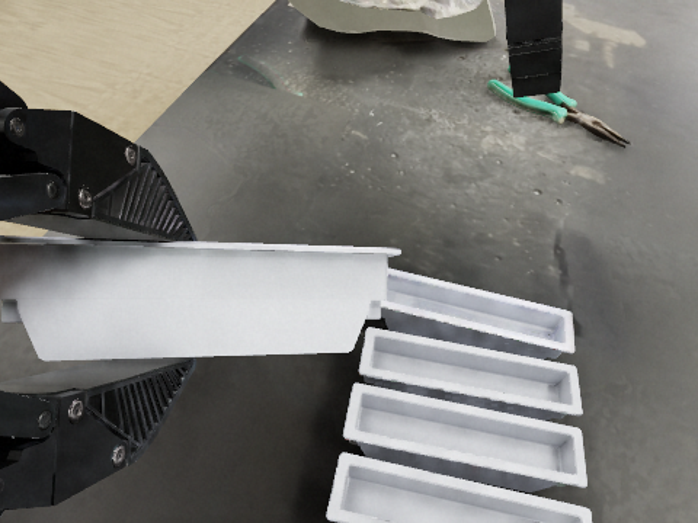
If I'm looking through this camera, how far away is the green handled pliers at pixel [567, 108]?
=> Around 58.2 cm
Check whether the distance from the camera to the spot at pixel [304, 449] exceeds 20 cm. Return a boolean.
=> True
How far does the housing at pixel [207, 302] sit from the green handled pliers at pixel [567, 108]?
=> Around 53.2 cm
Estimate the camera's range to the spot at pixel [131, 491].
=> Around 29.8 cm
